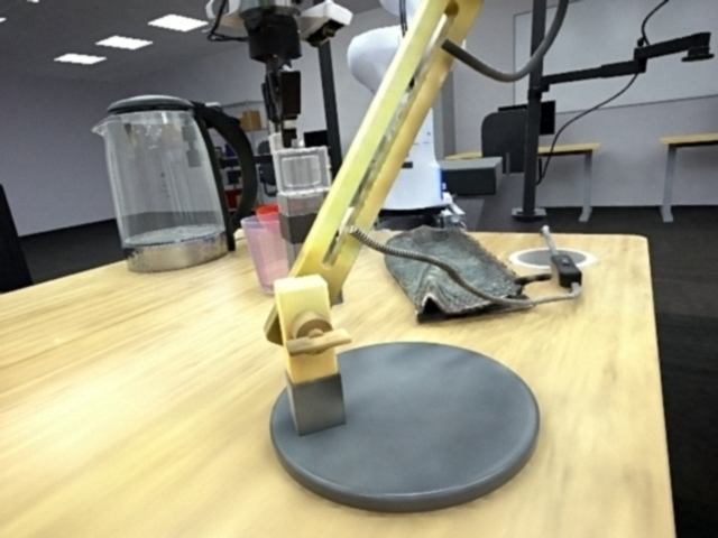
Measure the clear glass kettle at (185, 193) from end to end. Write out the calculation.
True size ≈ 24.4 cm
Edge pixels: (160, 95), (204, 264)
Size in pixels = √((204 − 160)² + (264 − 95)²) = 175 px
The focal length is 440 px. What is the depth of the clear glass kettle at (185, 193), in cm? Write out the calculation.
Depth = focal length × true size ÷ size in pixels = 440 × 24.4 ÷ 175 = 61.3 cm
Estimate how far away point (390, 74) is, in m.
0.217
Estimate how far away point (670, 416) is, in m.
1.416
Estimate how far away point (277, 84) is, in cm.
62.1
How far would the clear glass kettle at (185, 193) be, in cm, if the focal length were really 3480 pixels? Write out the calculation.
Depth = focal length × true size ÷ size in pixels = 3480 × 24.4 ÷ 175 = 485.2 cm
